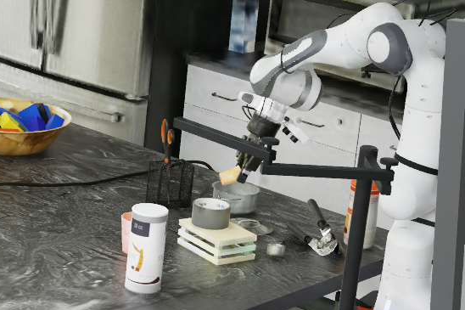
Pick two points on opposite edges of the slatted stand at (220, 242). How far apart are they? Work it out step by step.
Real span ≈ 18.8 cm
Edges: (178, 239), (256, 246)
Apparent span = √((256 - 178)² + (246 - 239)²) = 78 px
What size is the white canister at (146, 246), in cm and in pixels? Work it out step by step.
Real span ≈ 17.4 cm
Edges: (142, 293), (149, 216)
Apparent span = √((149 - 142)² + (293 - 216)²) = 77 px
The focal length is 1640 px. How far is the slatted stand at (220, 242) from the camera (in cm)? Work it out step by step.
Distance = focal length × real span / apparent span = 1640 × 18.8 / 78 = 395.3 cm
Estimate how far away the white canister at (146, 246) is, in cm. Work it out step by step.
Distance = focal length × real span / apparent span = 1640 × 17.4 / 77 = 370.6 cm
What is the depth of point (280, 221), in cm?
406.7
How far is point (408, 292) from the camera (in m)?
3.712
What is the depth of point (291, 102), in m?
3.940
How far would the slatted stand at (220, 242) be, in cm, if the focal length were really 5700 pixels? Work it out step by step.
Distance = focal length × real span / apparent span = 5700 × 18.8 / 78 = 1373.8 cm
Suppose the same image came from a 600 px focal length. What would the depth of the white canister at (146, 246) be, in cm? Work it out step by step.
Distance = focal length × real span / apparent span = 600 × 17.4 / 77 = 135.6 cm
